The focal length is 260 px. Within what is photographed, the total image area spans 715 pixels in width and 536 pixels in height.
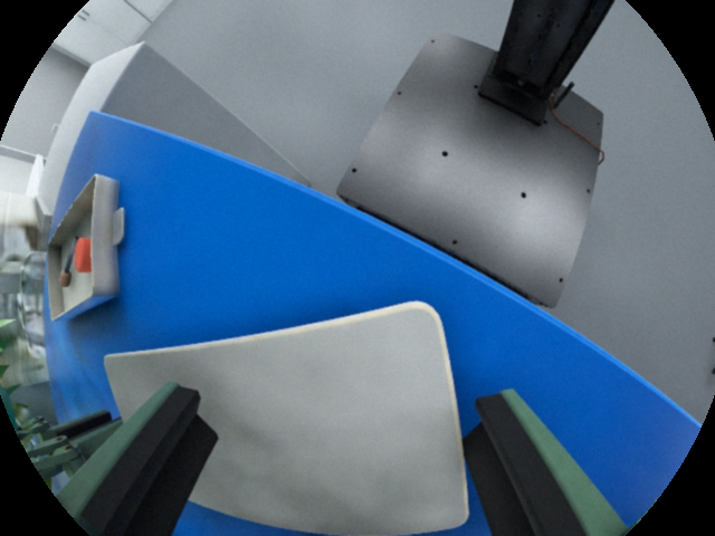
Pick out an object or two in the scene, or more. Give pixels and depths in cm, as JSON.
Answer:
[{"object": "shallow rectangular container", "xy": [102, 284], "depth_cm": 11.2}]

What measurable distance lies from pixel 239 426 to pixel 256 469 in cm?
2.0

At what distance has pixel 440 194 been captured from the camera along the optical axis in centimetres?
48.8

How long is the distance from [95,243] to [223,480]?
161 mm

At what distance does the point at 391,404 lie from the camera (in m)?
0.063

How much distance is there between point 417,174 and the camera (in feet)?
1.634

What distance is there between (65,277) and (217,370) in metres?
0.252

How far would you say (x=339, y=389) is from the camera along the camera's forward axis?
6.6 cm

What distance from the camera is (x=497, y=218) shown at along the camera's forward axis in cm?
46.3

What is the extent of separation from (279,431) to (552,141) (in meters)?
0.691

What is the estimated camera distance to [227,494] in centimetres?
7.5

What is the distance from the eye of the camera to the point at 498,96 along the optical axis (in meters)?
0.448

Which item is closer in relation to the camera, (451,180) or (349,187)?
(451,180)

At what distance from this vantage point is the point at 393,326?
6.4cm

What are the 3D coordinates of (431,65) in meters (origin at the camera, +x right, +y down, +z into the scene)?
(0.185, -0.504, 0.495)

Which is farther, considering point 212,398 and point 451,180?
point 451,180

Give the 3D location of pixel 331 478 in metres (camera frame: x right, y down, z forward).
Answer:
(-0.009, 0.069, 0.066)

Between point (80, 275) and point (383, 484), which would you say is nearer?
point (383, 484)
